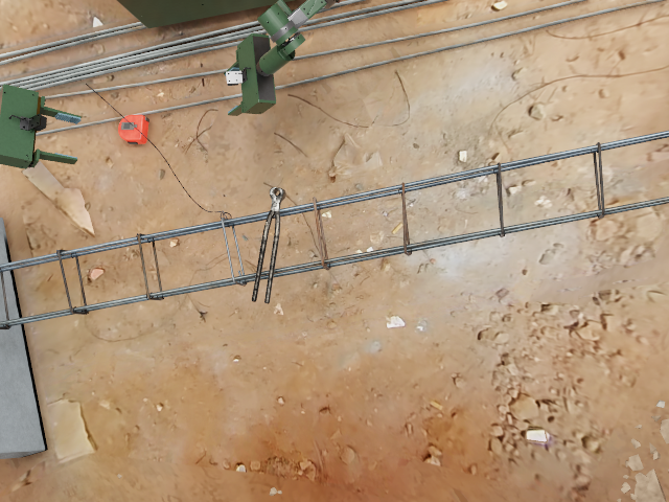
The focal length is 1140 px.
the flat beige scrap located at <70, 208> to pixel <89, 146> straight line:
0.16 m.
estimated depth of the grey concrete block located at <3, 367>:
2.67 m.
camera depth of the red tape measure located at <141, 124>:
2.77 m.
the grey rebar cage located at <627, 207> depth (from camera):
2.25 m.
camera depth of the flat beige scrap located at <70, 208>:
2.82 m.
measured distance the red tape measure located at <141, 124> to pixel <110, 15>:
0.33 m.
